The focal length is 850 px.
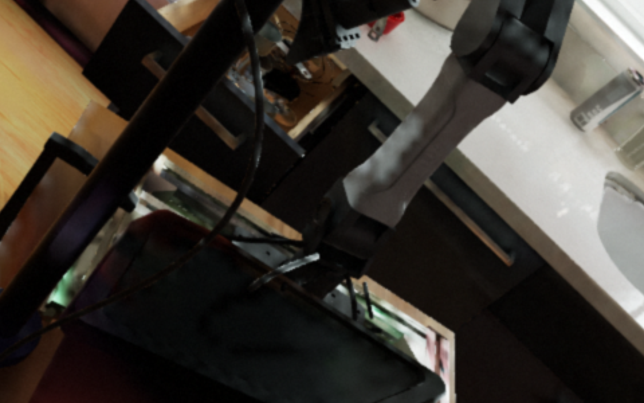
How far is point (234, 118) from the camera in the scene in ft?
3.802

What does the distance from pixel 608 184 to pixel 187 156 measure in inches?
38.92

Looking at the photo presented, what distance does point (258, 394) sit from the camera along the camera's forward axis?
70.2 cm

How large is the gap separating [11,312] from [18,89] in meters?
1.559

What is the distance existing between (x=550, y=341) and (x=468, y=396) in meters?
0.208

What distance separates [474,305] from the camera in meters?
1.510

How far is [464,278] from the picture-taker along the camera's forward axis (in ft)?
4.900

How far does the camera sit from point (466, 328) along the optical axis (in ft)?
5.050

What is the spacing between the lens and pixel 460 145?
4.554ft

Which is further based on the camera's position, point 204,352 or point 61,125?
point 61,125

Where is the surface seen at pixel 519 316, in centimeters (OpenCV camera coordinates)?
(34.8, 20.2, 148.9)

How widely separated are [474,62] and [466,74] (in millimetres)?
14

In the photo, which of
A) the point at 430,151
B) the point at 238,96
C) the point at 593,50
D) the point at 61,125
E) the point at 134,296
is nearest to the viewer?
the point at 134,296

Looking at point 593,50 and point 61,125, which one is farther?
point 61,125

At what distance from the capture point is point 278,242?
89.1 cm

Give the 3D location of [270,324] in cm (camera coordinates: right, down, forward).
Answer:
(-4.7, 11.2, 77.4)

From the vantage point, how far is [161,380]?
692 mm
